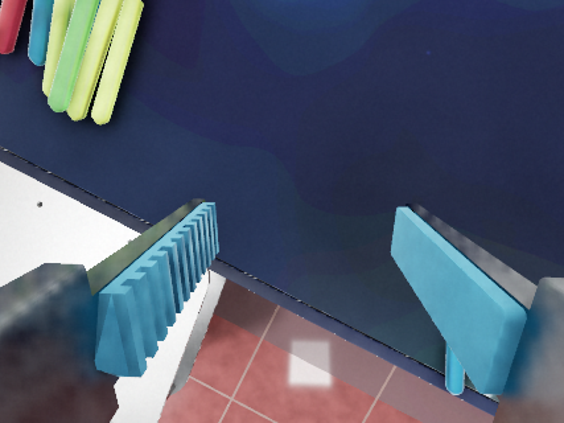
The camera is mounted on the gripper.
Q: What's the extra depth of the point at (201, 299) beyond the blue swatter at (35, 53)?
Options: 3.9 centimeters | 7.9 centimeters | 16.1 centimeters | 32.8 centimeters
A: 32.8 centimeters
Q: What's the extra depth of the point at (252, 350) beyond the point at (136, 122)?
Options: 74.5 centimeters | 135.9 centimeters
A: 74.5 centimeters
Q: What's the extra depth of the red-handled swatter at (12, 28) beyond the point at (432, 15)?
Options: 1.7 centimeters | 0.9 centimeters | 3.0 centimeters | 0.5 centimeters
A: 3.0 centimeters
Q: depth from camera for the yellow swatter at (128, 27)
Options: 8.8 centimeters | 13.7 centimeters | 21.4 centimeters
A: 21.4 centimeters
Q: Estimate how far from the lens the green-handled swatter at (78, 21) is.
Options: 8.6 centimeters | 20.4 centimeters | 13.2 centimeters | 31.4 centimeters
A: 20.4 centimeters
